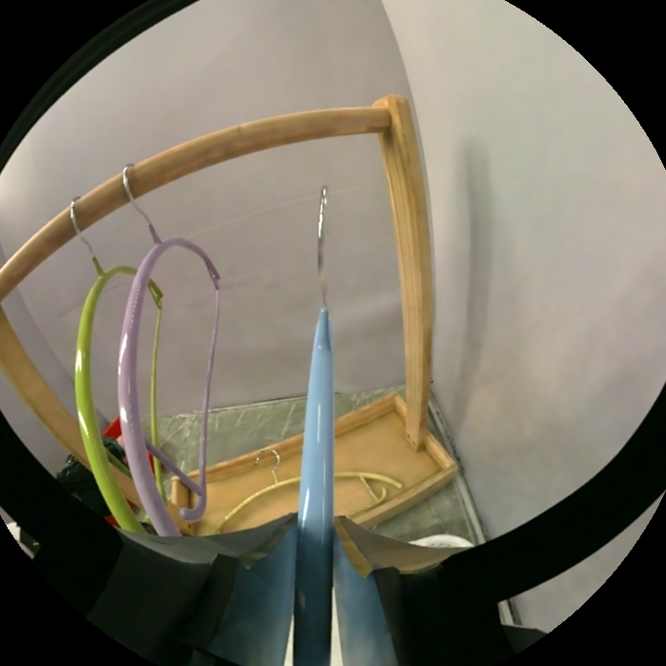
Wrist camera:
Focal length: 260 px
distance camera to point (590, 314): 127 millimetres
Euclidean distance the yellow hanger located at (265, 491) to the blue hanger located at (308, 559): 465 millimetres
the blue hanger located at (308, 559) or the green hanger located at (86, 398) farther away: the green hanger
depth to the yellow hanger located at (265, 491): 428 millimetres
